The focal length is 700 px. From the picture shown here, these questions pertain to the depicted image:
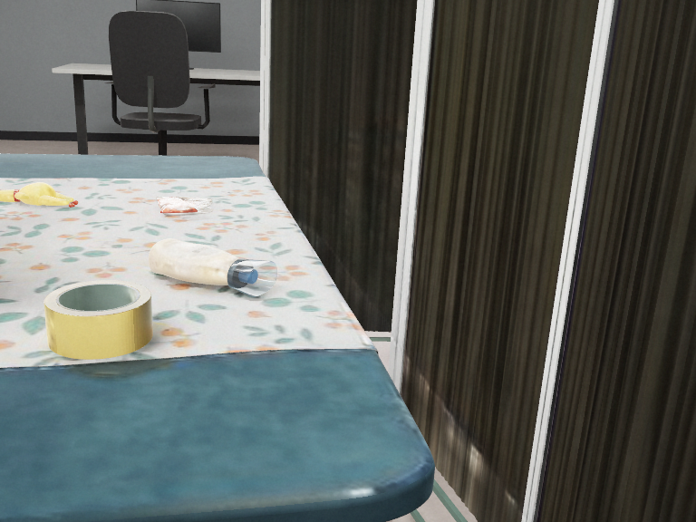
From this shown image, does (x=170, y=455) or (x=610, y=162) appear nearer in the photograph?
(x=170, y=455)

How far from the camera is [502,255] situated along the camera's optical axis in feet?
3.88

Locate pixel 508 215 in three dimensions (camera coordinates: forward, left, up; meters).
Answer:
(1.158, -0.266, 0.076)

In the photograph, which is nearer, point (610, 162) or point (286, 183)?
point (610, 162)

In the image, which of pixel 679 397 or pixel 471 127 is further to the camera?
pixel 471 127

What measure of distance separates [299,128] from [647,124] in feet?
4.32

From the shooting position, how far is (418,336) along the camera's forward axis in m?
1.51

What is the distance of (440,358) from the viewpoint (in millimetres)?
1415

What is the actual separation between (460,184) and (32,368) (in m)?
0.86

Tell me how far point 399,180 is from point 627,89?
121.5 cm

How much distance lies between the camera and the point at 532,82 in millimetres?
1075

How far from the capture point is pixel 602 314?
84.9 centimetres

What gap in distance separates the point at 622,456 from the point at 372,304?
140.6 cm

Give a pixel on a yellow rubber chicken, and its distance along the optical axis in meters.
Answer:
[44,192], 1.194 meters

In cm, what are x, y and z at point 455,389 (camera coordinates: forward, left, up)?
(136.7, -20.9, -25.0)

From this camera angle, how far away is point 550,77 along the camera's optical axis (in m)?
1.03

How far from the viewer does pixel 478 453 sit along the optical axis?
1.30m

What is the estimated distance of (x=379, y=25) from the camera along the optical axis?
1880 millimetres
